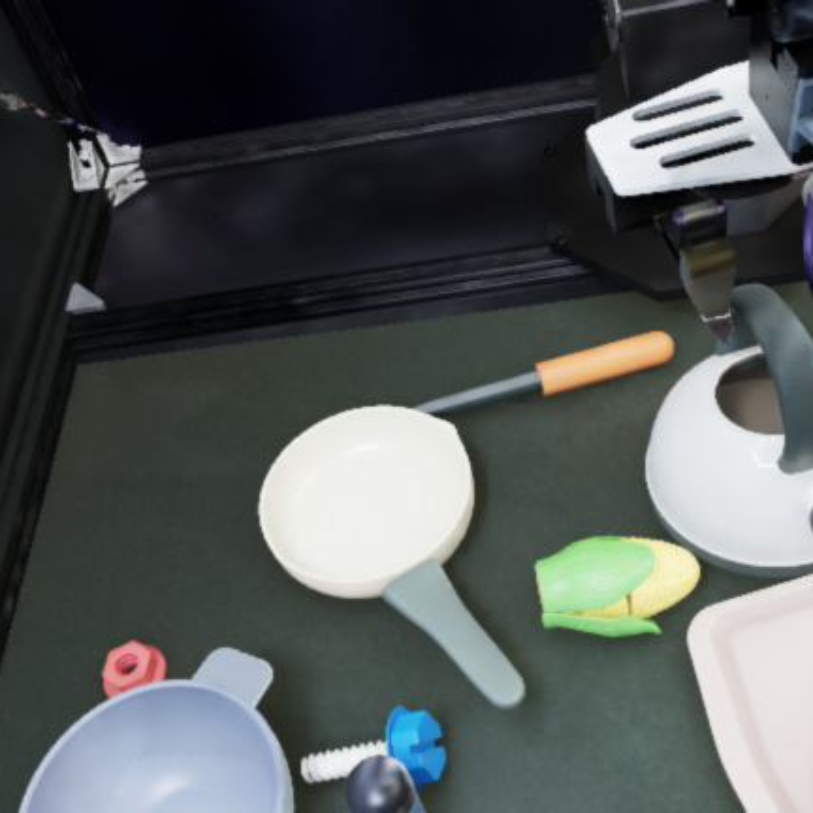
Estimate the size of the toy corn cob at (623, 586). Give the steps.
Actual span ≈ 7.6 cm
Endpoints: (538, 586), (693, 586)
Span in pixels = 693 - 538 = 155 px
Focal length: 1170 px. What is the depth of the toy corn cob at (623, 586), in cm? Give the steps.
Depth = focal length × actual span / span in pixels = 1170 × 7.6 / 155 = 57.4 cm
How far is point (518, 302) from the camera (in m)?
0.741
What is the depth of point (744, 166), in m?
0.416
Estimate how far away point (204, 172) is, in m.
0.893
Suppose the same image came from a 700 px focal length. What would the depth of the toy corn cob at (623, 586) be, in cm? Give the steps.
Depth = focal length × actual span / span in pixels = 700 × 7.6 / 155 = 34.3 cm
